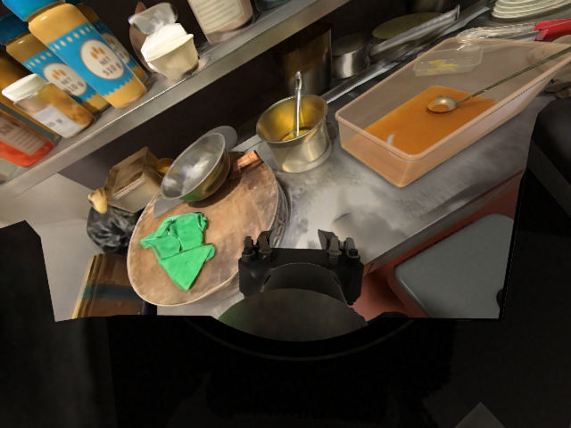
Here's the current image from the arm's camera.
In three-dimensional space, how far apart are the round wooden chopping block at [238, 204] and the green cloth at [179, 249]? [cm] About 16.2 cm.
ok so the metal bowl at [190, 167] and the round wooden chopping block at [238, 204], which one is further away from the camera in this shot The metal bowl.
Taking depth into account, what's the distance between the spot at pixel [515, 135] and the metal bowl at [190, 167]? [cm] About 78.2 cm.
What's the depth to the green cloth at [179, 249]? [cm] About 37.3 cm.
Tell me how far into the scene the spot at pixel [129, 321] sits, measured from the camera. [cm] About 1.4 cm.
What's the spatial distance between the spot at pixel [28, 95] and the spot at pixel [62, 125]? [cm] About 5.6 cm.
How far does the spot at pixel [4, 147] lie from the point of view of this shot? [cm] About 34.8 cm.
